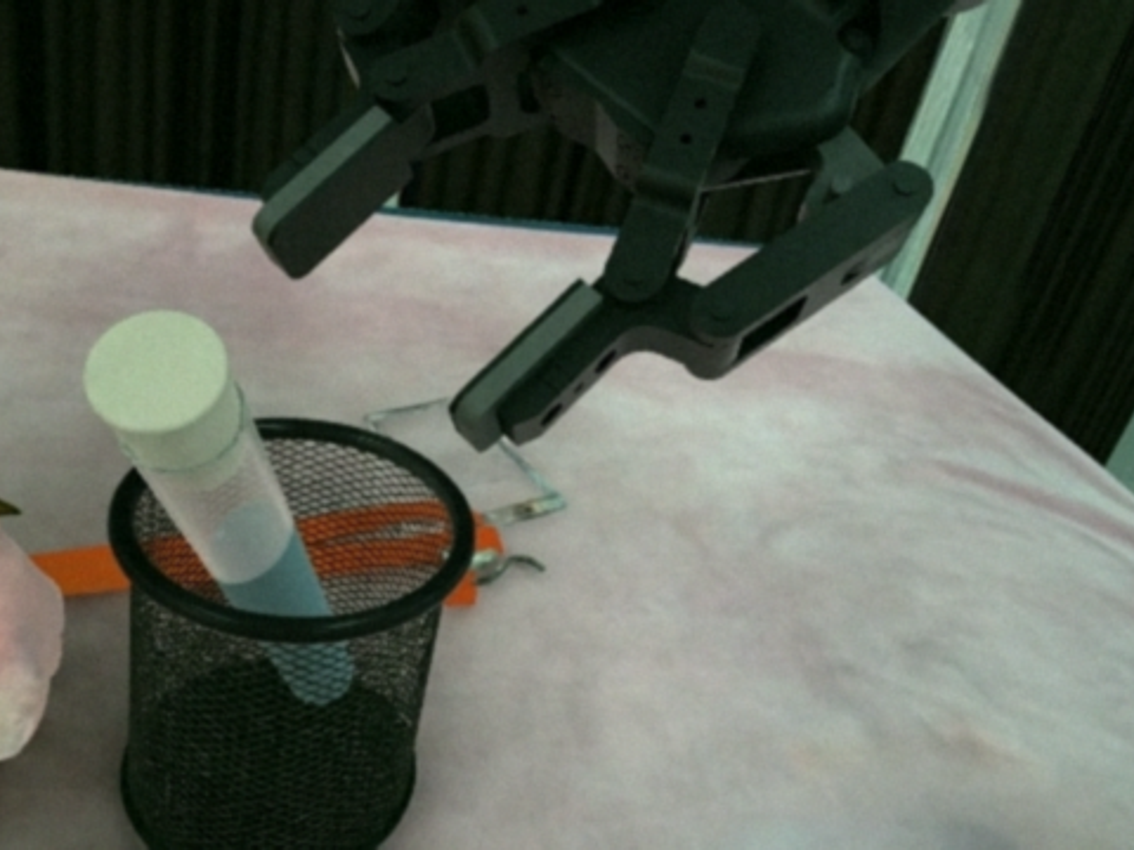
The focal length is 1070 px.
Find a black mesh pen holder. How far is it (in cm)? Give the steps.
Pixel: (159, 818)
Endpoints: (130, 633), (437, 633)
Apparent size = 437 - 130 = 307 px
Real size ~ 7.5 cm
Distance = focal length * real size / apparent size = 1070 * 7.5 / 307 = 26.1 cm
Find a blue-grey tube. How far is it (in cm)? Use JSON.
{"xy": [251, 513], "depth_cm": 19.1}
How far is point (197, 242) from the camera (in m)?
0.618
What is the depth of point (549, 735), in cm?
35.4
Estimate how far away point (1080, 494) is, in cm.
58.5
